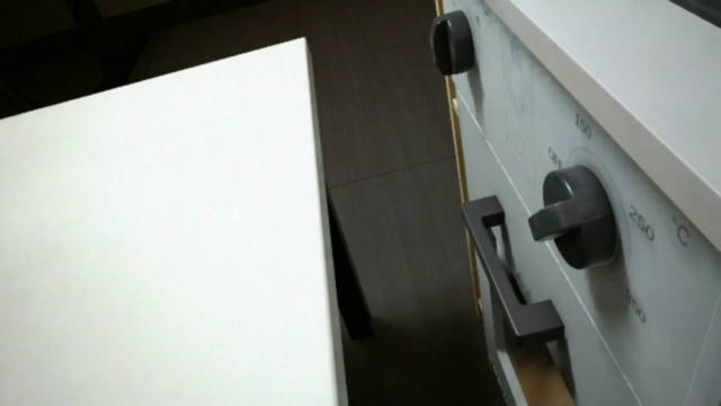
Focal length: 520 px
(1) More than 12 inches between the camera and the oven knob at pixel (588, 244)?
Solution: no
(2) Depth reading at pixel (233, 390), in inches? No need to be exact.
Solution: 9 inches
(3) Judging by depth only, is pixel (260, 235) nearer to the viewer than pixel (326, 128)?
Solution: yes
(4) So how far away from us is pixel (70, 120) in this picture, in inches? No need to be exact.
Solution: 21 inches
